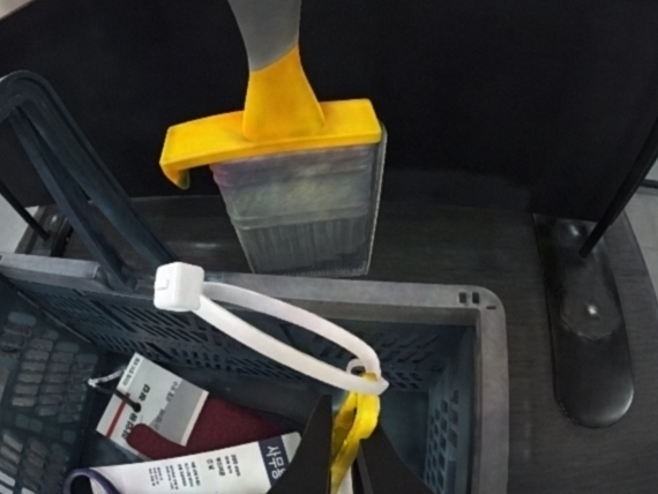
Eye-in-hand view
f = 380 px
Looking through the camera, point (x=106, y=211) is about 111 mm away.
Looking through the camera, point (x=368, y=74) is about 240 mm away.
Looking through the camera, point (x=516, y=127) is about 253 mm away.
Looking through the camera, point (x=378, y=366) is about 85 mm away.
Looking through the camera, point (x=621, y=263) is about 294 mm away.
